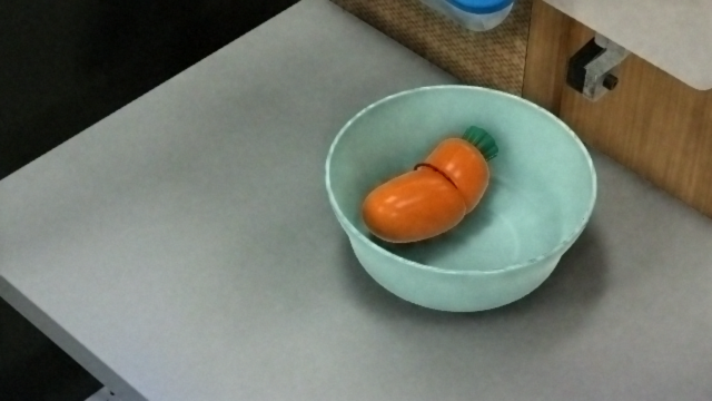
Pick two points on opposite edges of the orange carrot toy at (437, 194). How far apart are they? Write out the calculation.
Physical span ~ 3.5 cm
Edges: (417, 164), (458, 223)
Span in the image = sqrt((458 - 417)**2 + (223 - 164)**2) = 72 px
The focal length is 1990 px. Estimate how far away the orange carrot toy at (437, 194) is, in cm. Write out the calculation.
Distance = focal length * physical span / span in the image = 1990 * 3.5 / 72 = 96.7 cm
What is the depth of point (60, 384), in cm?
143.3
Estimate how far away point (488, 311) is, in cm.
94.5
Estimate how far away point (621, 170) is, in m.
1.017
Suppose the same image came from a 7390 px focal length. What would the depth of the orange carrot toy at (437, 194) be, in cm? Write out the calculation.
Distance = focal length * physical span / span in the image = 7390 * 3.5 / 72 = 359.2 cm
